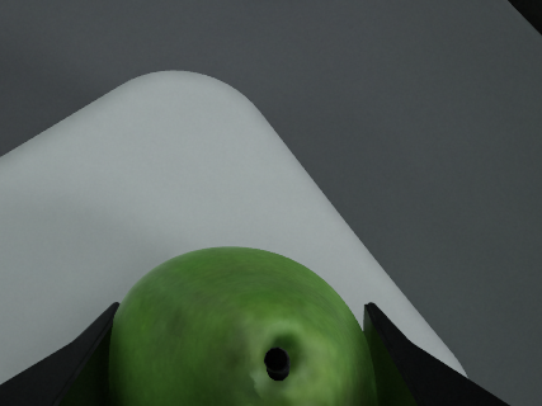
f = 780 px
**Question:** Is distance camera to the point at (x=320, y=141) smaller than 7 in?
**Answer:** No.

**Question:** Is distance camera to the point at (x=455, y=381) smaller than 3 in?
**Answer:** No.

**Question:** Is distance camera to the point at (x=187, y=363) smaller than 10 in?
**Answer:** Yes.

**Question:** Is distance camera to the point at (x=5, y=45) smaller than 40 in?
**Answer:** Yes.

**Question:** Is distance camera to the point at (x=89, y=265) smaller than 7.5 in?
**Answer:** No.

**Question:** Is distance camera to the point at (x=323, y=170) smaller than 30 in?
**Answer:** Yes.

